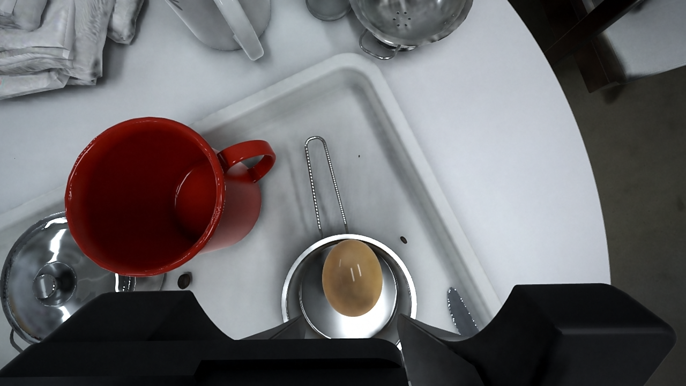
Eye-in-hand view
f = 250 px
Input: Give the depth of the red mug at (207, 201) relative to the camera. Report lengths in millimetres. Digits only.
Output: 218
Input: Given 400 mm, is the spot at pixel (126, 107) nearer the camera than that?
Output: yes
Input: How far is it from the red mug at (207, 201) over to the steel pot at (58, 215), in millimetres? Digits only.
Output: 97
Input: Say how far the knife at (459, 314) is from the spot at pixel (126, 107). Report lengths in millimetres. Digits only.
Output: 354
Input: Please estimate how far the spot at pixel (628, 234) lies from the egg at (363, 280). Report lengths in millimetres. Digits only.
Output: 1290
